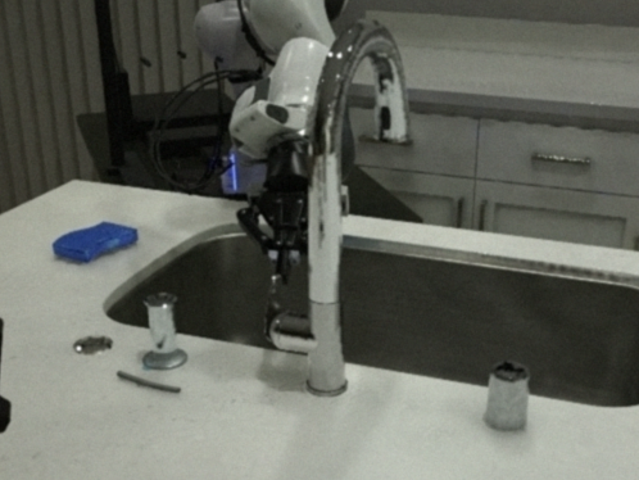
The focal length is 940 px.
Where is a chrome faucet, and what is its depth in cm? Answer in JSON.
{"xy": [330, 362], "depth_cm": 104.3}
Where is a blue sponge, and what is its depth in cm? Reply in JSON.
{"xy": [113, 236], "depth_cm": 142.5}
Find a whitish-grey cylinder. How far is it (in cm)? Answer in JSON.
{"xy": [503, 397], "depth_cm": 98.0}
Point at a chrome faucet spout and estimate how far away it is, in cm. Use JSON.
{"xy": [322, 279], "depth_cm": 100.1}
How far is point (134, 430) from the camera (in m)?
0.987
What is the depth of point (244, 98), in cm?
125.3
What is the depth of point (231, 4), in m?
1.810
